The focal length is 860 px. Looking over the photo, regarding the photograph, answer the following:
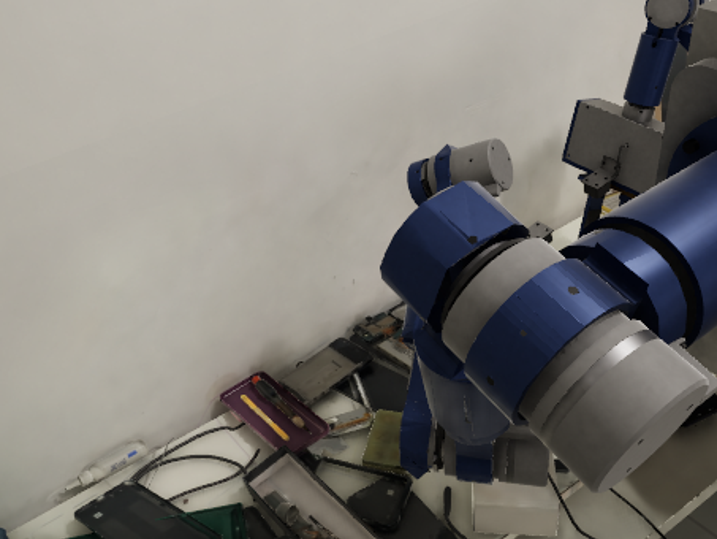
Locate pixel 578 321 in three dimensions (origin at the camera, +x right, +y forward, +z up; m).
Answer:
(0.099, 0.395, -0.023)

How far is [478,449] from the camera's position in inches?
27.11

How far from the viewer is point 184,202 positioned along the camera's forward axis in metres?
0.980

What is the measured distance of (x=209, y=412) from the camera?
3.791 ft

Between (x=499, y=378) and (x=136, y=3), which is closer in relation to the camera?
(x=499, y=378)

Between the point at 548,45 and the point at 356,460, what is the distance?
2.165ft

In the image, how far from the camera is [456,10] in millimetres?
1123

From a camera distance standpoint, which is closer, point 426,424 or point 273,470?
point 426,424

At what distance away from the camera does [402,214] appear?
4.034ft

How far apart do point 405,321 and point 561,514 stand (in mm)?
365

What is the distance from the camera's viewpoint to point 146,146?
3.010ft

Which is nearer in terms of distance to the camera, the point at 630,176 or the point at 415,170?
the point at 415,170

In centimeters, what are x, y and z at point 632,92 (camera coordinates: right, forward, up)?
(32.6, 104.8, 21.1)

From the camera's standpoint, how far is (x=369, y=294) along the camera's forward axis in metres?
1.259

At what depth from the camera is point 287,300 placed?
3.794ft

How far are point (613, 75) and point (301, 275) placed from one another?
63.3 cm

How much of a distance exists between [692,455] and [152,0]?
809 mm
